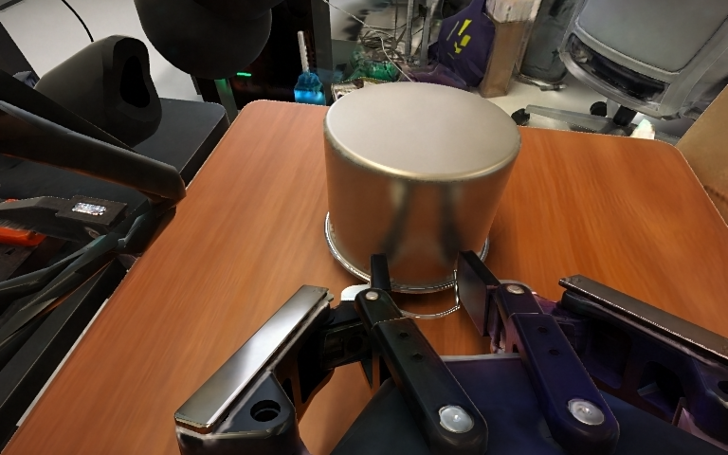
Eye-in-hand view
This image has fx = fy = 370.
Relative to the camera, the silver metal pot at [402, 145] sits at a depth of 0.151 m.
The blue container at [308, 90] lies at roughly 1.426 m from the camera.
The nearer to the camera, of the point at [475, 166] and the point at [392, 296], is the point at [475, 166].
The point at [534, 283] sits 0.198 m from the camera.
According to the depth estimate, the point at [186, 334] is 0.178 m from the camera.
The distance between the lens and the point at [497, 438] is 0.073 m.
